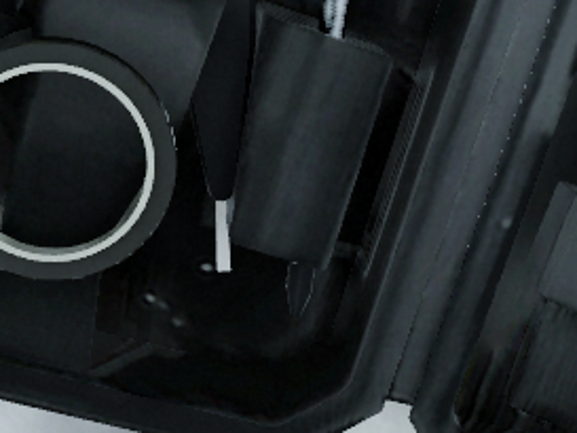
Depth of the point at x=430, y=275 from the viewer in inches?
Its depth is about 9.6 inches.

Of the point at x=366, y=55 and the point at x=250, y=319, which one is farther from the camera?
The point at x=250, y=319 lies farther out.

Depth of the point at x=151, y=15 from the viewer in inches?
About 8.8 inches from the camera.

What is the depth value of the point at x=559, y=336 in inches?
The depth is 10.8 inches.

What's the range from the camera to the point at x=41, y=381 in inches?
It's about 9.5 inches away.

